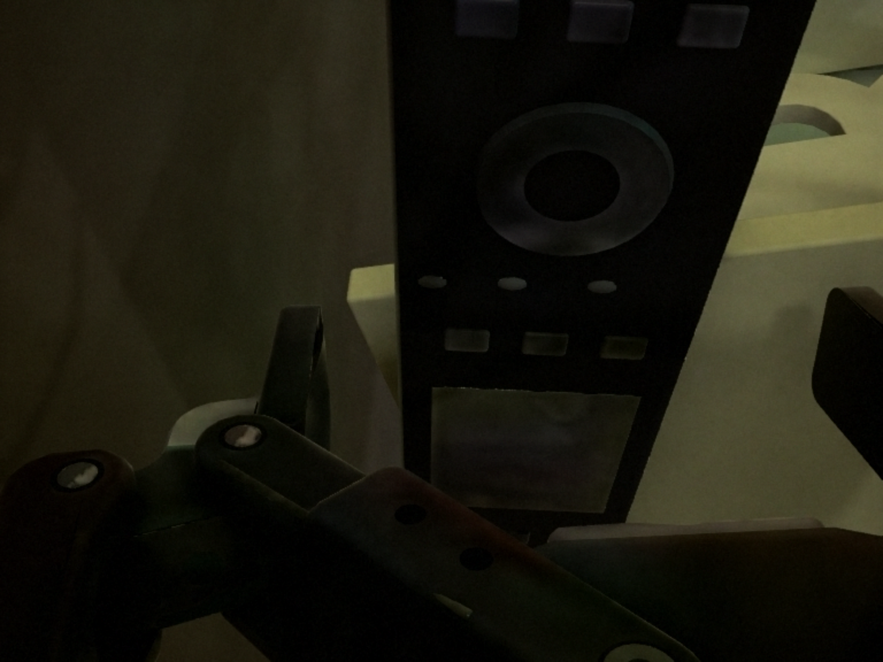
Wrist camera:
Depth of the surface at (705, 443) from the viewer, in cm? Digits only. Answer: 22.4
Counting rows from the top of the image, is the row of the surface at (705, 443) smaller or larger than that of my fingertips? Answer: Larger
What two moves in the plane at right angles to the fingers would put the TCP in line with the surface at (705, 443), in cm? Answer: 4.3 right, 5.0 down
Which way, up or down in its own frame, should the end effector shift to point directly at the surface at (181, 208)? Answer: down
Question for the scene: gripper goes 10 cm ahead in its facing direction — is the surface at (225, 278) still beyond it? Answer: Yes
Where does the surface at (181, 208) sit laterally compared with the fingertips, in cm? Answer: 9.8 left
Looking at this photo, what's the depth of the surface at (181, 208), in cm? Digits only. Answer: 30.3
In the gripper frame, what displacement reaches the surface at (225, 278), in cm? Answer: 9.0 left, 5.9 down, 15.7 forward
